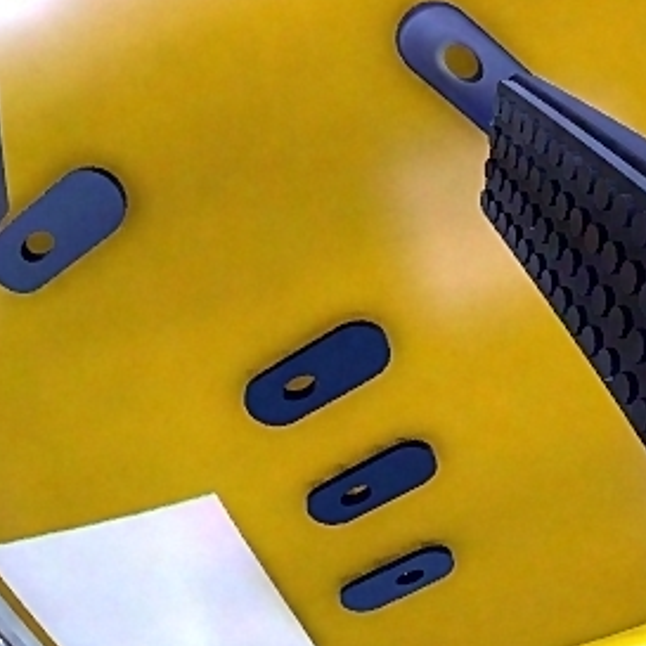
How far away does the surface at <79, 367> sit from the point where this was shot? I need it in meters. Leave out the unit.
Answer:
0.253
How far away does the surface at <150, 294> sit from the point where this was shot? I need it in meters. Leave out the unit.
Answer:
0.238
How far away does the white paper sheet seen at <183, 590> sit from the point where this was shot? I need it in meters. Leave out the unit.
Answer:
0.321
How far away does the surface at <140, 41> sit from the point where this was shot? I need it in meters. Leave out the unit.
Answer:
0.193
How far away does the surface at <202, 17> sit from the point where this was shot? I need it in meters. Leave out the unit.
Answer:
0.191
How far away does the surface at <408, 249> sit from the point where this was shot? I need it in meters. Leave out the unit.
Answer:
0.234
